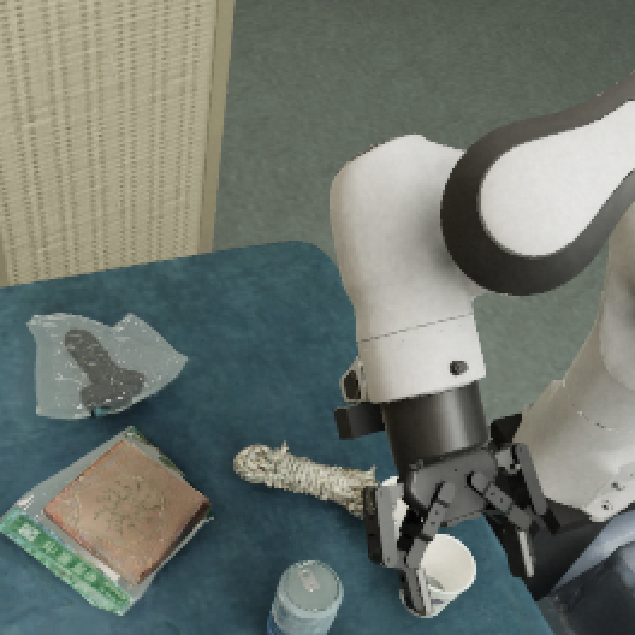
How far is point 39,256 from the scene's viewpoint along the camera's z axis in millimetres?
1714

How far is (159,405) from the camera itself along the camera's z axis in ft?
3.623

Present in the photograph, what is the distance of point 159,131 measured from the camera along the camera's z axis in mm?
1710

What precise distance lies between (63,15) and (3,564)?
889 millimetres

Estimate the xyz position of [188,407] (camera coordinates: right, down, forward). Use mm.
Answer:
(-163, 118, 1109)

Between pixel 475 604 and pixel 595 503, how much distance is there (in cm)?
21.6

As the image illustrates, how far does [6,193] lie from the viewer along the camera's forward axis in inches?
62.14

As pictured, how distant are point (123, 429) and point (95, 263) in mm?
815

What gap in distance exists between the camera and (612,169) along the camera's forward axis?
53.1 cm

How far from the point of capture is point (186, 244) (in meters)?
1.955

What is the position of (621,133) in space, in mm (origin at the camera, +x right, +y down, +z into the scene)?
(174, -100, 534)

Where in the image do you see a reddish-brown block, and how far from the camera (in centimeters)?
[140,506], 96.1 centimeters

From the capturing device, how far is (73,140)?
1600 millimetres

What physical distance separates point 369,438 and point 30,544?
17.25 inches

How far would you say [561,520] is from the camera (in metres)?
1.055
